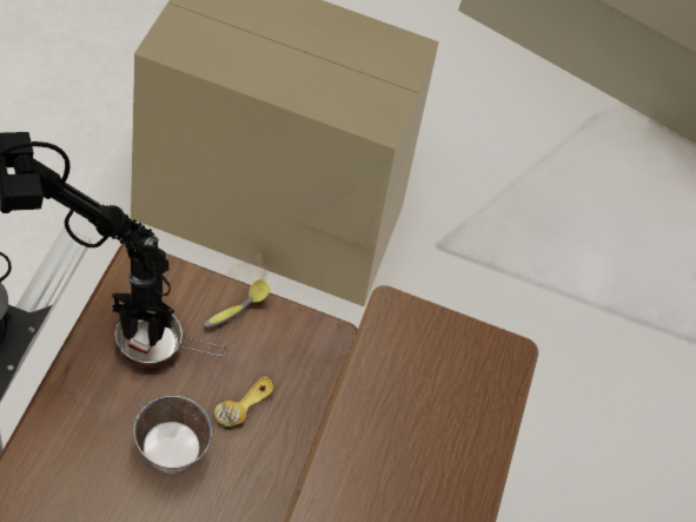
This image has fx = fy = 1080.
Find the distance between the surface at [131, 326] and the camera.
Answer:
Approximately 1.59 meters.
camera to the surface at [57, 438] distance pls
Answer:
It's 1.53 meters away.
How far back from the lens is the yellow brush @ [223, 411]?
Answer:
It's 1.59 meters away.
